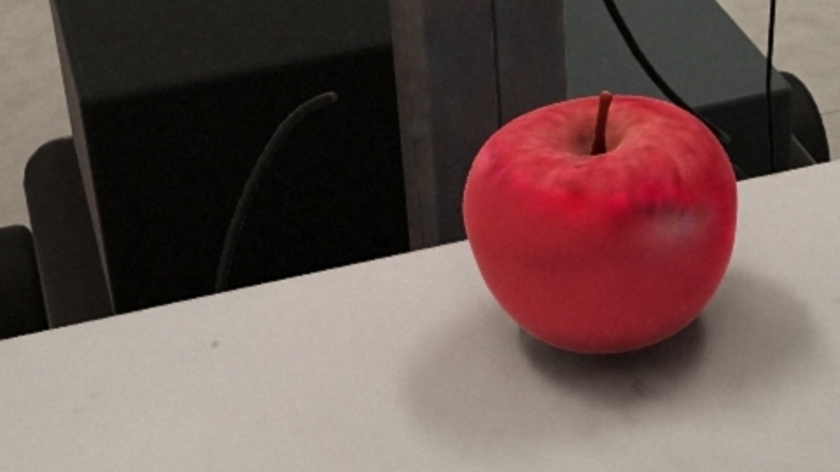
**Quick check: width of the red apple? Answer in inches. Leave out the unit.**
3.0

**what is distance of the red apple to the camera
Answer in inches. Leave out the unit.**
22.0

